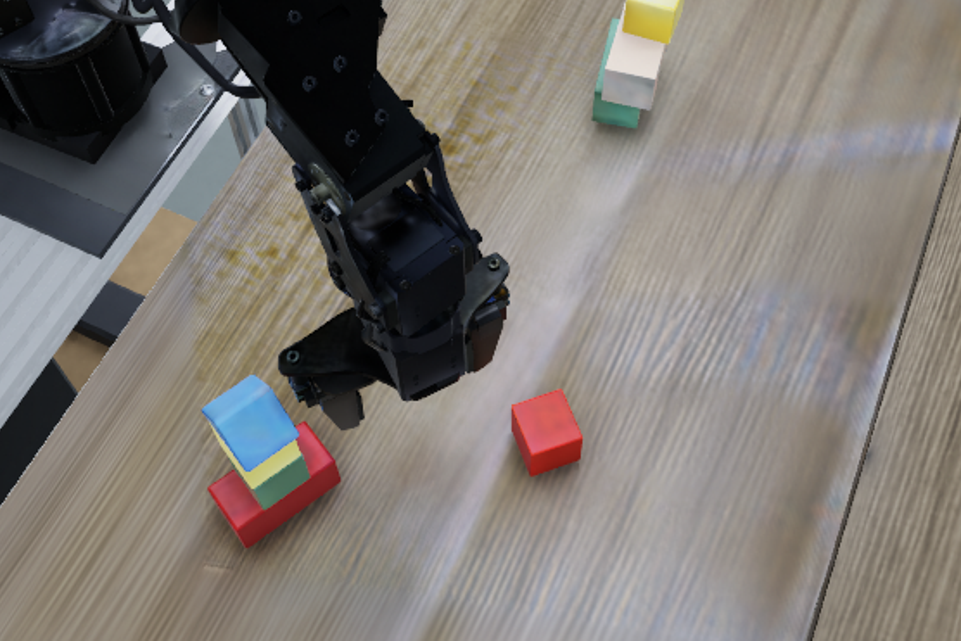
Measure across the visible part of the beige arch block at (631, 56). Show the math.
Real size ≈ 3.1 cm
Edge pixels: (610, 51), (661, 64)
Size in the image = √((661 - 610)² + (64 - 51)²) = 53 px
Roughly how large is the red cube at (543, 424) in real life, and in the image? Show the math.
Real size ≈ 3.9 cm
Edge pixels: (534, 397), (558, 466)
Size in the image = √((558 - 534)² + (466 - 397)²) = 73 px
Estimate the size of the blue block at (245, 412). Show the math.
Real size ≈ 3.8 cm
Edge pixels: (229, 390), (274, 453)
Size in the image = √((274 - 229)² + (453 - 390)²) = 77 px
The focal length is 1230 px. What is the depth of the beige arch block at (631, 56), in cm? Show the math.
Distance from the camera = focal length × real size / size in the image = 1230 × 3.1 / 53 = 71.9 cm
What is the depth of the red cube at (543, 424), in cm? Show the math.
Distance from the camera = focal length × real size / size in the image = 1230 × 3.9 / 73 = 65.7 cm
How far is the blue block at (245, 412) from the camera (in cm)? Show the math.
Distance from the camera = focal length × real size / size in the image = 1230 × 3.8 / 77 = 60.7 cm
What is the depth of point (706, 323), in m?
0.695
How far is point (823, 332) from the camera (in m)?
0.688
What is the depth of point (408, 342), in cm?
45.2
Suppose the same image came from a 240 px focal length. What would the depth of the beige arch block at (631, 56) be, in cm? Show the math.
Distance from the camera = focal length × real size / size in the image = 240 × 3.1 / 53 = 14.0 cm
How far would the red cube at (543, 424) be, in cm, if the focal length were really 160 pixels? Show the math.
Distance from the camera = focal length × real size / size in the image = 160 × 3.9 / 73 = 8.5 cm
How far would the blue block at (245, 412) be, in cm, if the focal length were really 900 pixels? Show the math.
Distance from the camera = focal length × real size / size in the image = 900 × 3.8 / 77 = 44.4 cm
